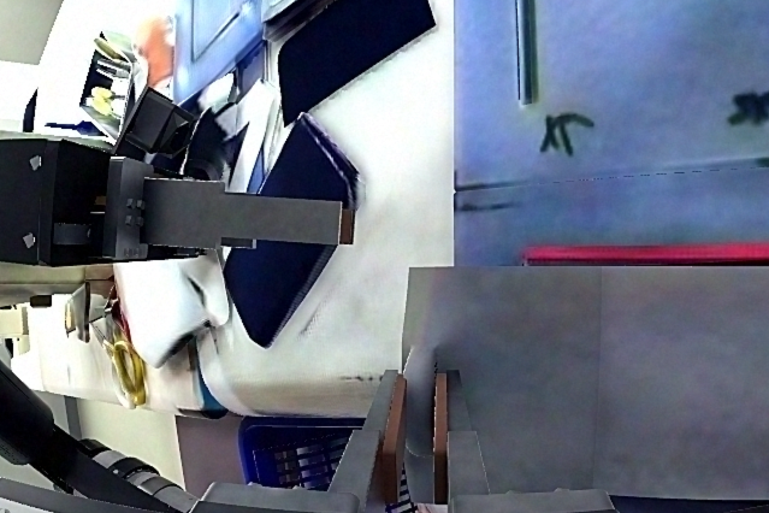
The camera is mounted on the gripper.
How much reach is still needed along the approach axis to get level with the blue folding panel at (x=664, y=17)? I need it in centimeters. 4.8 centimeters more.
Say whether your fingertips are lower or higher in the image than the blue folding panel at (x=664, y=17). In the image, the fingertips appear lower than the blue folding panel at (x=664, y=17).
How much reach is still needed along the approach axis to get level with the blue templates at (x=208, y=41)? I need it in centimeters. 29.3 centimeters more.
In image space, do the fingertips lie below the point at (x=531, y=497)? No.
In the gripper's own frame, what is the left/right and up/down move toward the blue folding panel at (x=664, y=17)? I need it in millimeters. Move 91 millimeters to the right and 126 millimeters up.
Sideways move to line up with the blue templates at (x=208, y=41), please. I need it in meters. About 0.192 meters to the left, I think.
